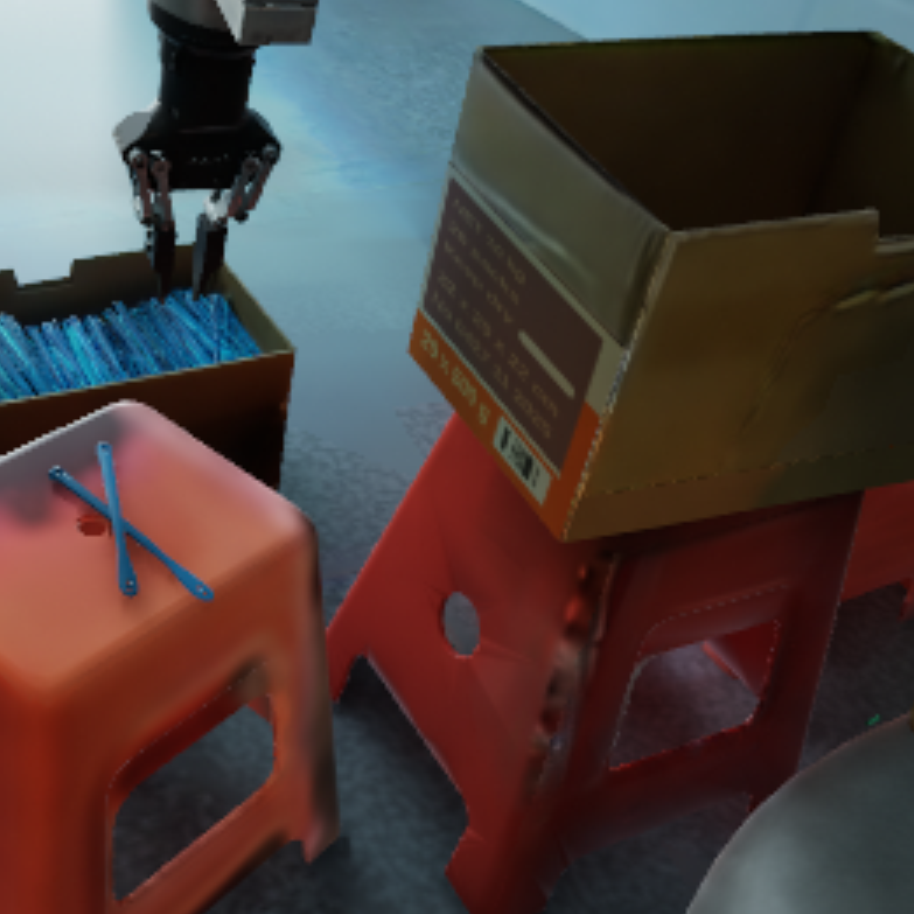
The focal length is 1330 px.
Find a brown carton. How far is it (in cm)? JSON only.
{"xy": [789, 271], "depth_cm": 72.3}
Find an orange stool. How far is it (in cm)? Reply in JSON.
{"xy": [40, 712], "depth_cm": 69.4}
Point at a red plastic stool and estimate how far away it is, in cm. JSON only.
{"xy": [558, 775], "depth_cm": 92.5}
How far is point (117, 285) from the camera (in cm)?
131.7
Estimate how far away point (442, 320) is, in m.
0.878
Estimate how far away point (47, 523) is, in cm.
79.1
